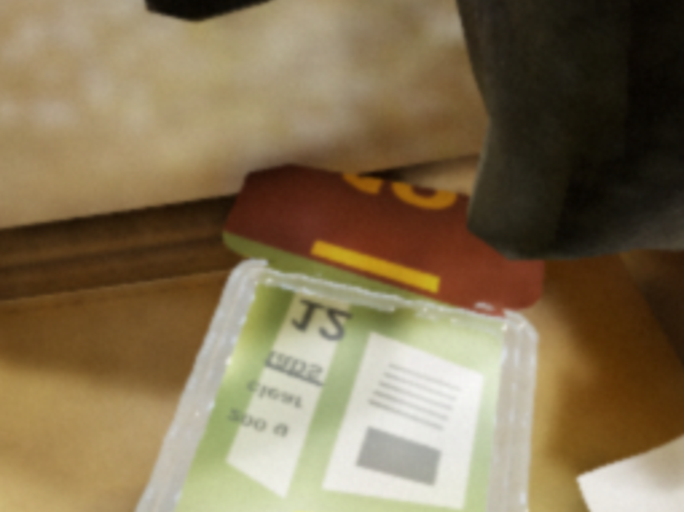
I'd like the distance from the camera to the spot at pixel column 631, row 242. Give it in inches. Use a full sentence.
The range from the camera to the spot at pixel column 631, row 242 is 3.1 inches.
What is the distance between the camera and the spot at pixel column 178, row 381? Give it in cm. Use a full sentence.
Measured from the camera, the spot at pixel column 178, row 381 is 18.1 centimetres away.
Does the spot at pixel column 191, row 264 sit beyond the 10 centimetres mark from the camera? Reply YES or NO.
YES
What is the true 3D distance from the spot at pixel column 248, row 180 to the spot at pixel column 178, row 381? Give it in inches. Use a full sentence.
The distance of the spot at pixel column 248, row 180 from the spot at pixel column 178, row 381 is about 2.8 inches.
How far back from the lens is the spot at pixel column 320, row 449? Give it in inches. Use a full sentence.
In this image, the depth of the spot at pixel column 320, row 449 is roughly 5.9 inches.
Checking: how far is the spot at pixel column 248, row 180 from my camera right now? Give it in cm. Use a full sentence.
The z-distance from the camera to the spot at pixel column 248, row 180 is 20.8 centimetres.
